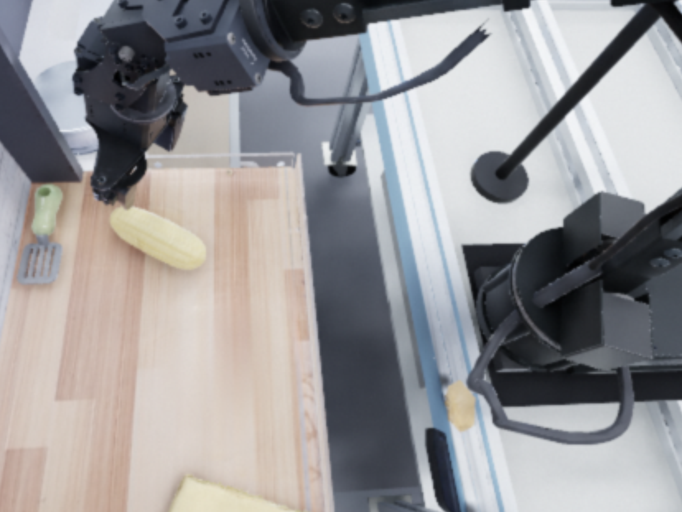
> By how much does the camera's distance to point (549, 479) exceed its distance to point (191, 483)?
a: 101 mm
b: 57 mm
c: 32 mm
a
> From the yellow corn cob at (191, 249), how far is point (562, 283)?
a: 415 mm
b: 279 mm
b
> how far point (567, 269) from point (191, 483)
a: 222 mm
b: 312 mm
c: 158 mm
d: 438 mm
b
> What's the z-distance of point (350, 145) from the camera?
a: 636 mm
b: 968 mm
b
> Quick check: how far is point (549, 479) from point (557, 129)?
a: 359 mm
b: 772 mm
a
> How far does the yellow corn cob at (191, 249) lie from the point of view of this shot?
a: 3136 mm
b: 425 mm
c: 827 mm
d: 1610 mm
b
